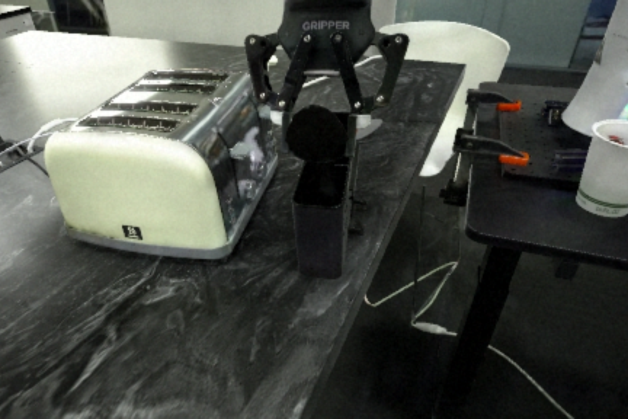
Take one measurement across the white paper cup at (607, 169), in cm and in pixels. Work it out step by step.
True size ≈ 13.1 cm
Opposite edges: (607, 119), (607, 216)
Size in the image = 216 - 119 = 97 px
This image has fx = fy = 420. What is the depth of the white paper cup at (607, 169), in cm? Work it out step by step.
Distance = focal length * true size / size in the image = 420 * 13.1 / 97 = 56.7 cm
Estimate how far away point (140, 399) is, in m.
0.42
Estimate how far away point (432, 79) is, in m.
1.07
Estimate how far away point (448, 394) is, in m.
1.14
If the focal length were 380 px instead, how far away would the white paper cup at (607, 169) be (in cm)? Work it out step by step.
Distance = focal length * true size / size in the image = 380 * 13.1 / 97 = 51.3 cm
